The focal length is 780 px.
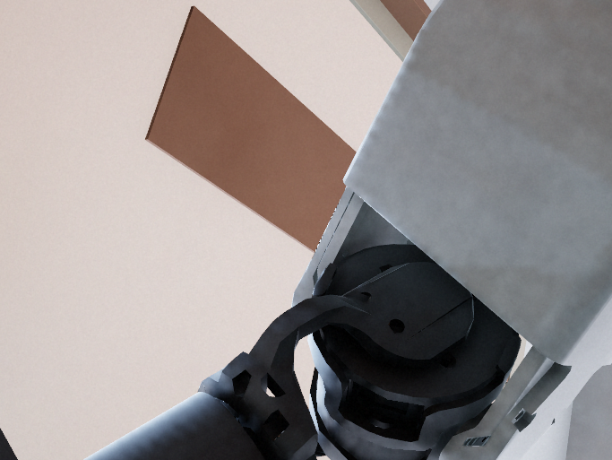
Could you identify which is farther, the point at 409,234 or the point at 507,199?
the point at 409,234

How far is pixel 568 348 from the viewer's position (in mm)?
206

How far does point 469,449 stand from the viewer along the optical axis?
233 mm

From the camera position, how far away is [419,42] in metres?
0.23

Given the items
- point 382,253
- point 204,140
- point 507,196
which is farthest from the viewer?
point 204,140

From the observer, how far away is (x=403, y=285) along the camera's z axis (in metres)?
0.24

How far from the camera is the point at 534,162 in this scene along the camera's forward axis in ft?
0.67

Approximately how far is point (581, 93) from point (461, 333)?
7.9 cm

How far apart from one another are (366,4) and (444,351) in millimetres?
885

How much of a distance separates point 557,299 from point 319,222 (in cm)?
76.4

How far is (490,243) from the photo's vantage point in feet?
0.70

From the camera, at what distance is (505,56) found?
0.21 meters

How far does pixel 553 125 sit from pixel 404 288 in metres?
0.07

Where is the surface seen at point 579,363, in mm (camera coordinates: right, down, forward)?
(78, 38, 222)

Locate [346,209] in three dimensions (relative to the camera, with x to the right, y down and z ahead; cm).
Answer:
(1.4, -0.7, 26.1)

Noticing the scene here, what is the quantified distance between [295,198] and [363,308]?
0.69m

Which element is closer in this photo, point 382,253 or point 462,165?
point 462,165

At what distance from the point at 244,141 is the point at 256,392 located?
2.170 feet

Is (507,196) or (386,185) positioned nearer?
(507,196)

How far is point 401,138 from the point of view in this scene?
0.765ft

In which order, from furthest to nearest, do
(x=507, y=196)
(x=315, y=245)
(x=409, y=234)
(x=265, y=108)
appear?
1. (x=315, y=245)
2. (x=265, y=108)
3. (x=409, y=234)
4. (x=507, y=196)

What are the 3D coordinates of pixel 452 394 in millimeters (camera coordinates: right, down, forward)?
(42, 48, 225)

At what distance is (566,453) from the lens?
5.349ft
